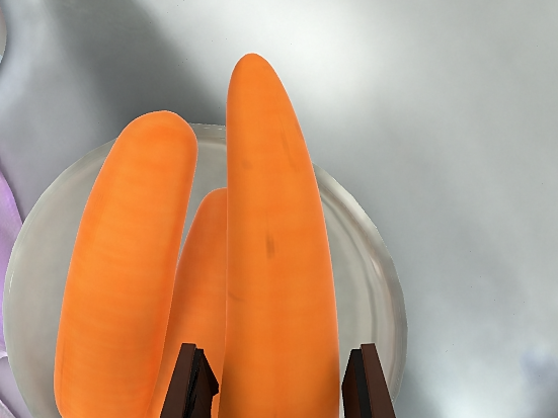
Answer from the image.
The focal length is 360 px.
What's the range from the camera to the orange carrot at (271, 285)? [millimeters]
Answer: About 94 mm.
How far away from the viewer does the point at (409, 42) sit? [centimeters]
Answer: About 20.4 cm.
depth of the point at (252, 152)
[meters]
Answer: About 0.096 m.
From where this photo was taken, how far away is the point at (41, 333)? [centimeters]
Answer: About 16.0 cm.
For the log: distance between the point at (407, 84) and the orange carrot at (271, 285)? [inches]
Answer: About 6.5 in.
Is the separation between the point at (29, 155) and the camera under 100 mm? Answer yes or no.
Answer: No.
